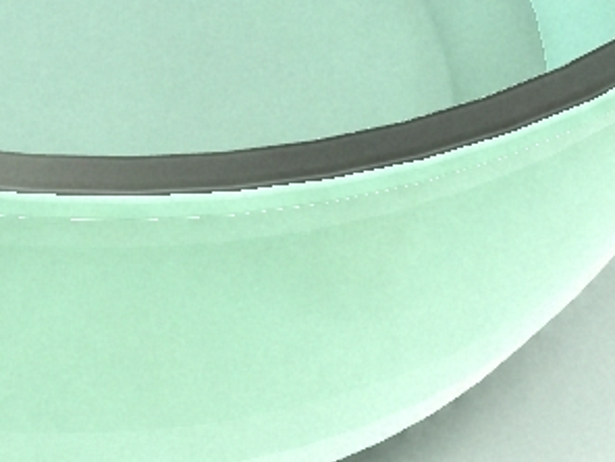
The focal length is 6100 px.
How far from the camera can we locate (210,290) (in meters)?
0.491

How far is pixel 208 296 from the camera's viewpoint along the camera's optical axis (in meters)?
0.491

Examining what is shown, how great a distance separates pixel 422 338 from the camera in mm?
513

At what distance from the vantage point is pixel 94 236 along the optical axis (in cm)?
48.0

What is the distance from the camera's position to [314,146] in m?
0.477

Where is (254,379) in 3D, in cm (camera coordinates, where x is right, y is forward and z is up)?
(-0.4, 50.7, -1.2)

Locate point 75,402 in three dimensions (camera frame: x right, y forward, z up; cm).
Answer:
(-1.9, 50.6, -1.4)

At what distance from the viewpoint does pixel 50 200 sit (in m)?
0.472

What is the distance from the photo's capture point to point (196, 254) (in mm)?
485

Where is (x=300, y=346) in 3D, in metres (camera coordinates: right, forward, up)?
(-0.001, 0.504, -0.010)

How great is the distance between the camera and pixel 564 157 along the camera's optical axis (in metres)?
0.496

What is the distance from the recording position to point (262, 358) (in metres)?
0.504
